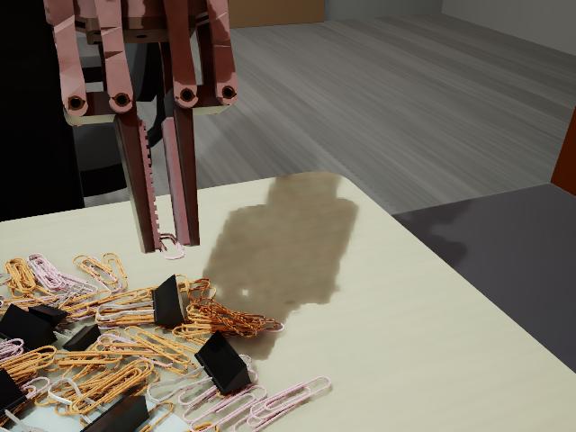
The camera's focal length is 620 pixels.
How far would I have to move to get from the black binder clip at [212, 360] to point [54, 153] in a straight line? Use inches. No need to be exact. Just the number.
18
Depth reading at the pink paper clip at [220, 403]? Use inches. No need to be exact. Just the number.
12
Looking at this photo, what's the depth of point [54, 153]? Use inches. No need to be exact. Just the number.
28
